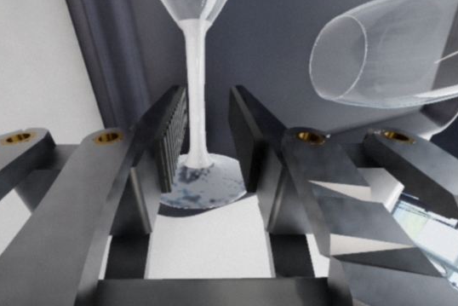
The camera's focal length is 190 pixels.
horizontal and vertical gripper correction for the clear wine glass at pixel (382, 72) - right by 4.3 in and up by 0.6 in
fingertip plane to the clear wine glass at pixel (382, 72) - 0.7 in
horizontal and vertical gripper correction for the spot at (226, 65) - right by 0.6 in and up by 0.6 in
the spot at (214, 227) lateral offset from jaws - right by 0.3 in
wrist frame vert delta from the gripper's centerline to the spot at (214, 227) - down by 5.1 in
the spot at (214, 227) forward distance from tips along the gripper's pointing direction - 0.6 in
